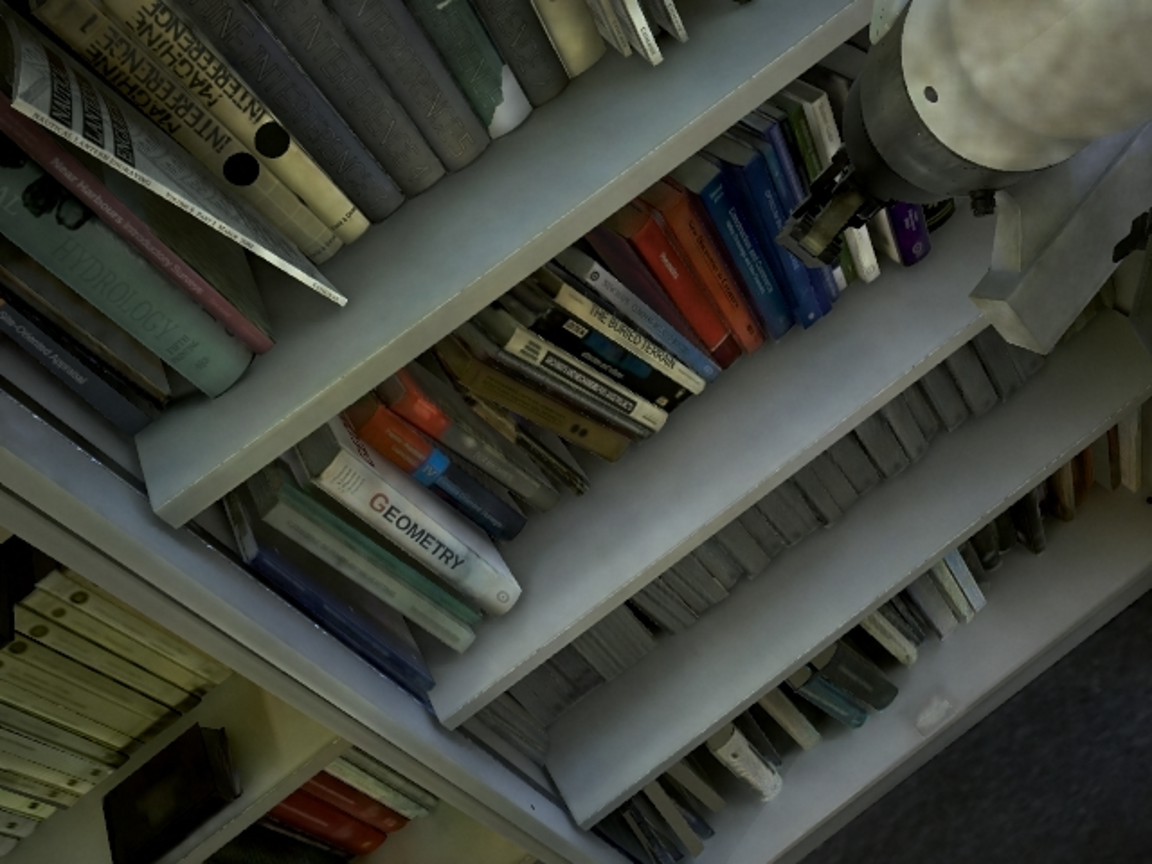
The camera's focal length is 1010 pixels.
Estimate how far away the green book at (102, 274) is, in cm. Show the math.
Physical size: about 4.6 cm
Edges: (82, 298), (130, 243)
Size in the image = sqrt((130 - 82)^2 + (298 - 243)^2) = 73 px
Distance = focal length * physical size / size in the image = 1010 * 4.6 / 73 = 63.6 cm
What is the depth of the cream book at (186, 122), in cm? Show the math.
Physical size: about 2.9 cm
Edges: (174, 137), (203, 104)
Size in the image = sqrt((203 - 174)^2 + (137 - 104)^2) = 44 px
Distance = focal length * physical size / size in the image = 1010 * 2.9 / 44 = 66.6 cm
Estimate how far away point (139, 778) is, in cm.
94.1
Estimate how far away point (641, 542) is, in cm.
99.9
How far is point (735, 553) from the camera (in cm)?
125.9
